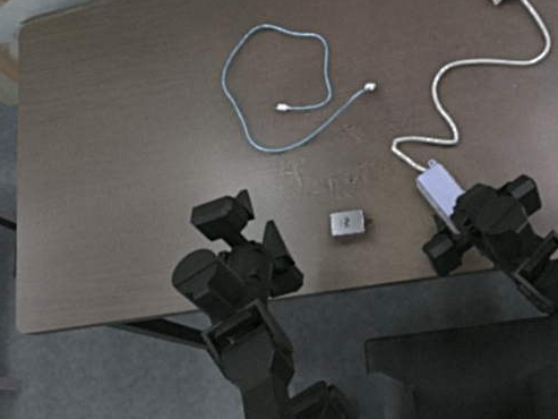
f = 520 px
Depth comparison between the spot at (x=268, y=401) and the light blue usb charging cable @ (x=283, y=108): which is farther?
Options: the light blue usb charging cable @ (x=283, y=108) | the spot at (x=268, y=401)
the light blue usb charging cable @ (x=283, y=108)
Depth comparison between the spot at (x=18, y=270) and the spot at (x=215, y=216): which is farther?
Options: the spot at (x=18, y=270) | the spot at (x=215, y=216)
the spot at (x=18, y=270)
Depth comparison between the spot at (x=36, y=355) and the spot at (x=412, y=324): which is farther?
Options: the spot at (x=36, y=355) | the spot at (x=412, y=324)
the spot at (x=36, y=355)
how far away is the spot at (x=263, y=151) from the camera in this shot
Options: 0.973 metres | 0.612 metres | 0.242 metres | 0.385 metres
0.973 metres
Any idea how far the light blue usb charging cable @ (x=283, y=108) is from the spot at (x=215, y=216)?
Options: 0.198 metres | 0.772 metres | 0.391 metres | 0.100 metres
0.391 metres
Report the point-to-point distance between the spot at (x=18, y=270) and the spot at (x=412, y=324).
Options: 0.991 metres | 0.637 metres | 1.541 metres | 0.410 metres
0.991 metres
Can you tell if the spot at (x=334, y=220) is more than 1 metre away from the camera?
Options: No | Yes
No
